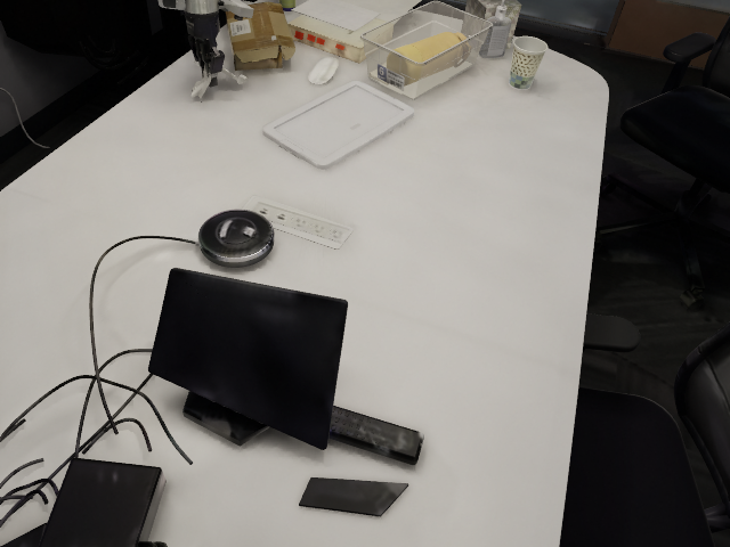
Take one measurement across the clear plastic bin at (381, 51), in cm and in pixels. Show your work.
Real size ≈ 35.9 cm
Edge pixels: (368, 75), (486, 20)
Size in the image = √((486 - 368)² + (75 - 20)²) = 130 px
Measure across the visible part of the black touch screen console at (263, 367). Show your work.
Real size ≈ 26.5 cm
Edge pixels: (152, 346), (336, 381)
Size in the image = √((336 - 152)² + (381 - 346)²) = 187 px
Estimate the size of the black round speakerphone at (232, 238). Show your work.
Real size ≈ 13.8 cm
Edge pixels: (198, 238), (274, 238)
Size in the image = 274 - 198 = 76 px
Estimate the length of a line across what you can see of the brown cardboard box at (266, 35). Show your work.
Real size ≈ 16.2 cm
Edge pixels: (230, 42), (290, 31)
Size in the image = √((290 - 230)² + (42 - 31)²) = 61 px
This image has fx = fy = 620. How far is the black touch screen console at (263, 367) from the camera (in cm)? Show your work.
Depth = focal length × real size / size in the image = 620 × 26.5 / 187 = 87.9 cm
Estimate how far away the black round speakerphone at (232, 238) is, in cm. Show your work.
Depth = focal length × real size / size in the image = 620 × 13.8 / 76 = 112.6 cm
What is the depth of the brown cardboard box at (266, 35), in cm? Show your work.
Depth = focal length × real size / size in the image = 620 × 16.2 / 61 = 164.7 cm
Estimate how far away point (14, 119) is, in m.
2.389
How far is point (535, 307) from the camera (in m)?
1.105
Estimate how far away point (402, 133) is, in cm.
145.3
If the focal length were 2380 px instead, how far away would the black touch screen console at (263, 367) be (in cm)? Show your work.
Depth = focal length × real size / size in the image = 2380 × 26.5 / 187 = 337.3 cm
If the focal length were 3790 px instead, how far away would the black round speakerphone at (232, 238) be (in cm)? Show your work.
Depth = focal length × real size / size in the image = 3790 × 13.8 / 76 = 688.2 cm
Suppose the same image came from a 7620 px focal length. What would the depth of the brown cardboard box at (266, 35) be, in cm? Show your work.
Depth = focal length × real size / size in the image = 7620 × 16.2 / 61 = 2023.7 cm
